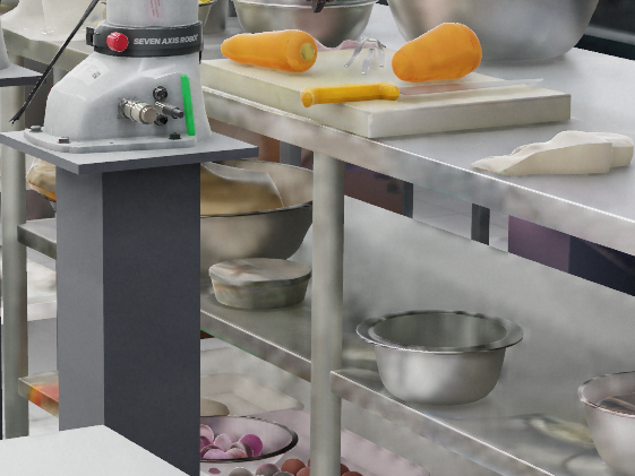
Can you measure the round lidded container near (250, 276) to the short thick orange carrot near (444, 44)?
Approximately 54 centimeters.
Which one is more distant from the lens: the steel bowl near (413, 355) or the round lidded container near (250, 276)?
The round lidded container.
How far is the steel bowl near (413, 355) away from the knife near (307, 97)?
Approximately 35 centimeters.
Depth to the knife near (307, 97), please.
Approximately 309 centimeters.
